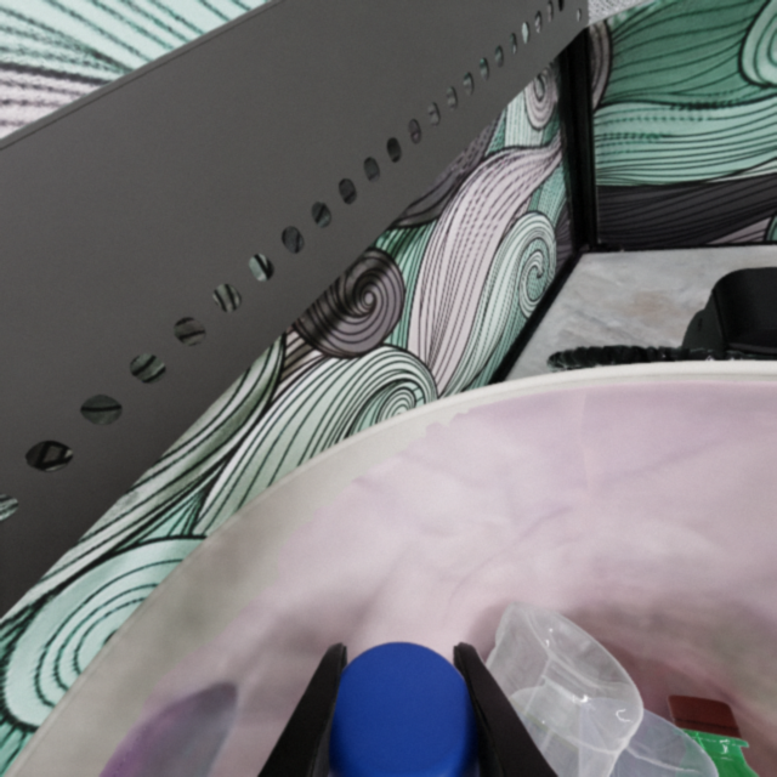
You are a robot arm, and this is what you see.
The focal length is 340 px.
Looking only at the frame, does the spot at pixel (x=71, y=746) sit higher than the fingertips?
no
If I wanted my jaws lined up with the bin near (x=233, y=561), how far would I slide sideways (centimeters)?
5.0 centimeters left
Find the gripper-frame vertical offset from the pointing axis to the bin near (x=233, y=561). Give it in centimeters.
0.8 centimeters up
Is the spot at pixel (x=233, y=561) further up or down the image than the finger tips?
up
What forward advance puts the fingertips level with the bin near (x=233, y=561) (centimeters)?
2.3 centimeters
